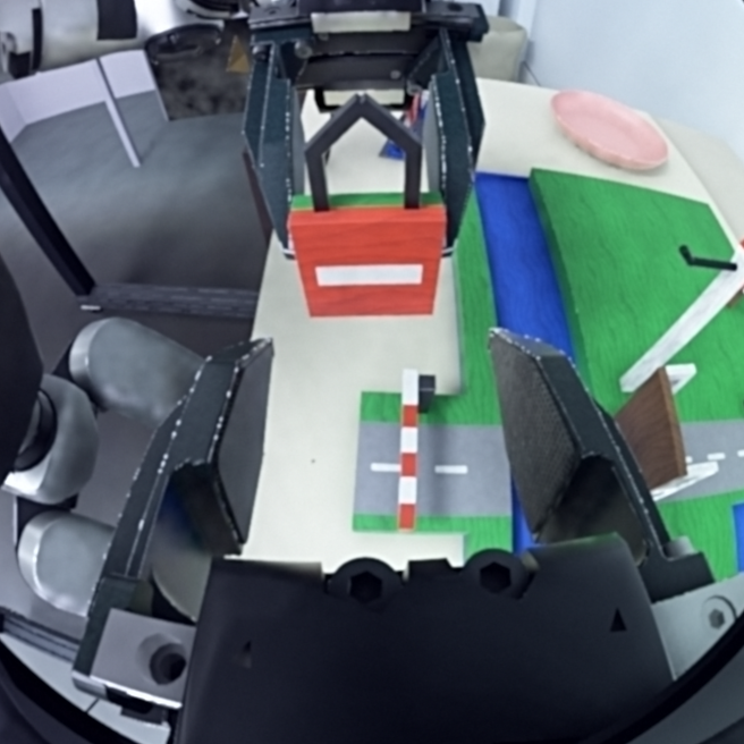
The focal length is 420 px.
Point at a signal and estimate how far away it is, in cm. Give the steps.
Position in the image: (389, 262)
Endpoints: (291, 205), (443, 205)
Span in the image = 443 - 291 = 152 px
Actual span: about 3.8 cm
Distance from the camera = focal length * actual span / span in the image = 420 * 3.8 / 152 = 10.5 cm
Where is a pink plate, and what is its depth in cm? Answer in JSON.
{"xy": [634, 141], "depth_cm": 48.5}
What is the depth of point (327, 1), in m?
0.094
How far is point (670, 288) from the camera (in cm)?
32.0
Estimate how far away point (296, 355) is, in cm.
32.9
